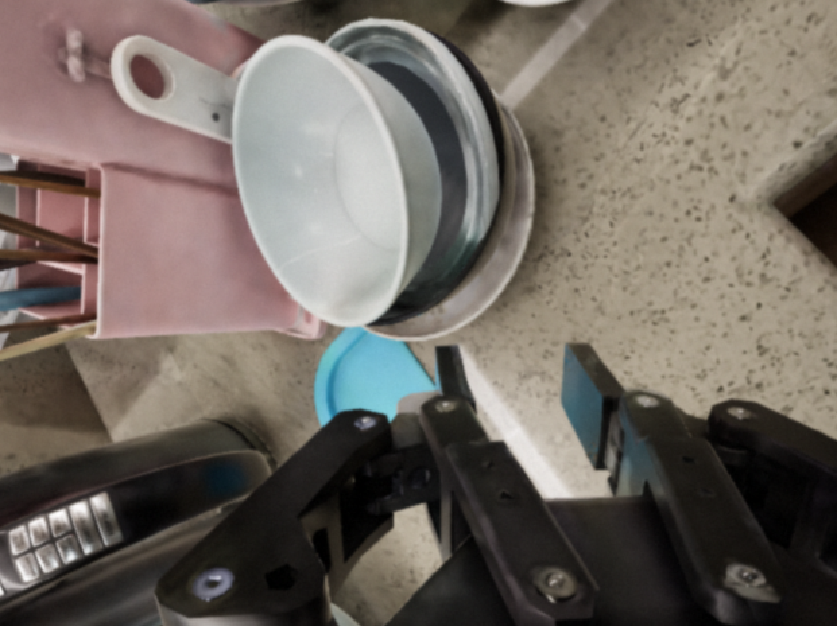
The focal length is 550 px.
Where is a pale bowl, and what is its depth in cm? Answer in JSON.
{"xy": [352, 179], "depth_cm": 34.7}
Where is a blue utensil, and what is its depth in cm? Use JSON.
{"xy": [30, 299], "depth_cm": 35.6}
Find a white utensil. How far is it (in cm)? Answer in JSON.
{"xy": [205, 113], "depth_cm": 32.1}
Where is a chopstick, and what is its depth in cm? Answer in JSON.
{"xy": [12, 253], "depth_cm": 29.7}
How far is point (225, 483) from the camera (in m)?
0.36
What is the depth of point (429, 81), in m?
0.28
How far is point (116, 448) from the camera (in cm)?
42.0
